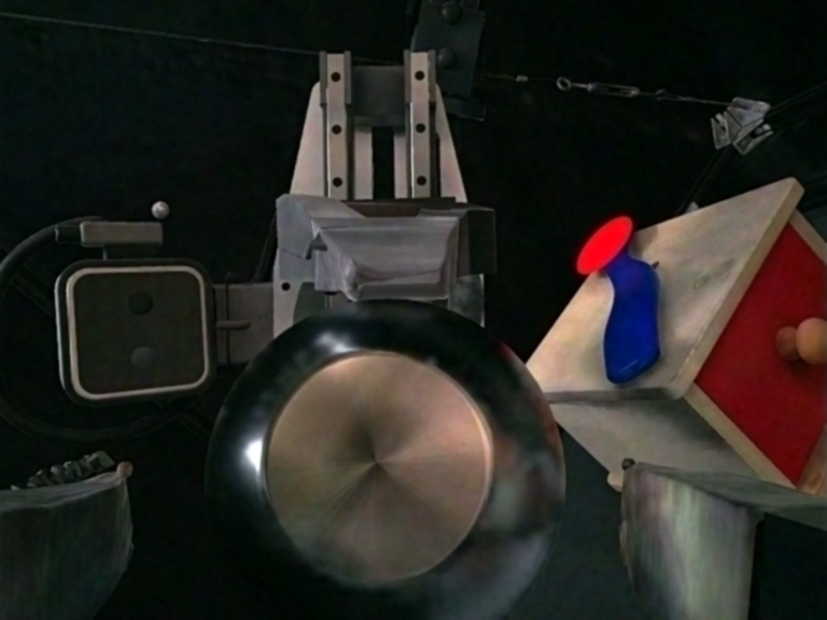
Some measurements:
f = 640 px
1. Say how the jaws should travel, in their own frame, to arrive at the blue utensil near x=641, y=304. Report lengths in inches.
Move 4.9 inches to the right, 1.4 inches down and 9.6 inches forward.
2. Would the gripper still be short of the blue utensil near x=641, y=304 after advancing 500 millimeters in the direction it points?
no
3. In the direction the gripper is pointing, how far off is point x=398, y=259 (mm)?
14 millimeters along the approach axis.
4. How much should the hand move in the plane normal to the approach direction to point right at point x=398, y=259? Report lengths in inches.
The sideways and vertical offset from the gripper's axis to point x=398, y=259 is 0.1 inches to the right and 1.2 inches up.
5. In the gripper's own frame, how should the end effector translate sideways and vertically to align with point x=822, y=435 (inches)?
The alignment correction needed for point x=822, y=435 in the gripper's own frame is 8.6 inches to the right and 4.1 inches down.
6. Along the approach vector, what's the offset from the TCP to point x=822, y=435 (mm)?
226 millimeters forward.
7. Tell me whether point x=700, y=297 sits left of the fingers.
no
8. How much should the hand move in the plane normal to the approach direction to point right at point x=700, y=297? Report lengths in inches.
To center point x=700, y=297 on the tool axis, the gripper moves 5.9 inches to the right and 1.2 inches down.
